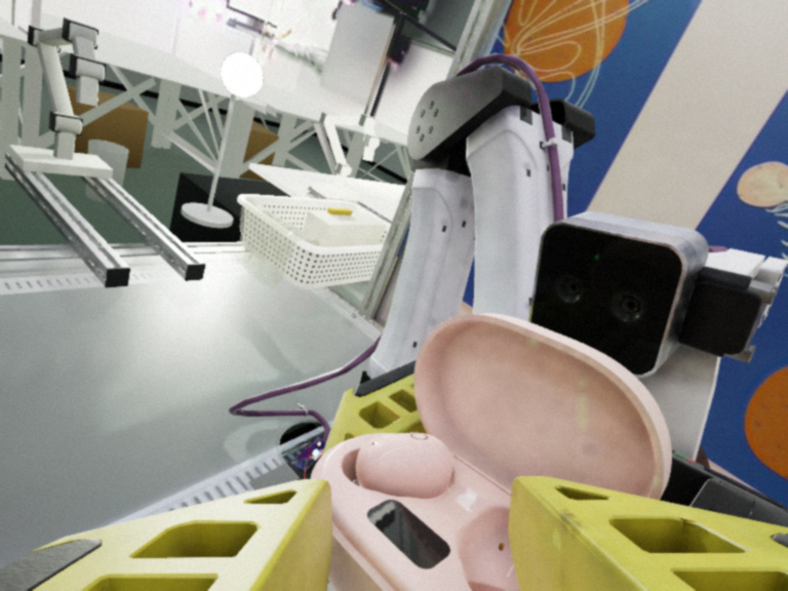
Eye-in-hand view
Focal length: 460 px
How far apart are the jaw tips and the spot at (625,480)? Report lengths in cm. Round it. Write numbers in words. Four centimetres.
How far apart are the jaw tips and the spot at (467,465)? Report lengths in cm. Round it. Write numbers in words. Three centimetres.
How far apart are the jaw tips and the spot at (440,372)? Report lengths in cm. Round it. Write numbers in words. Five centimetres.
